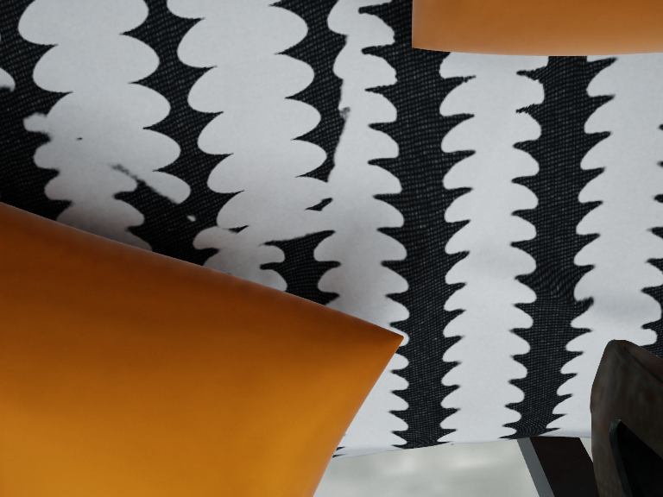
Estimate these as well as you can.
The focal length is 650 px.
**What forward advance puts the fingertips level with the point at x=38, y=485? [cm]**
9.3 cm

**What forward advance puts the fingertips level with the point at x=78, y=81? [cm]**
21.8 cm

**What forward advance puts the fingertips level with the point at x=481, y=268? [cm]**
19.5 cm

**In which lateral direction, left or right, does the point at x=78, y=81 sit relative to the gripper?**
left

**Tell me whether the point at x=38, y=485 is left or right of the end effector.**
left

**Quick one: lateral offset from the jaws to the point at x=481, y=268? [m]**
right 0.092 m

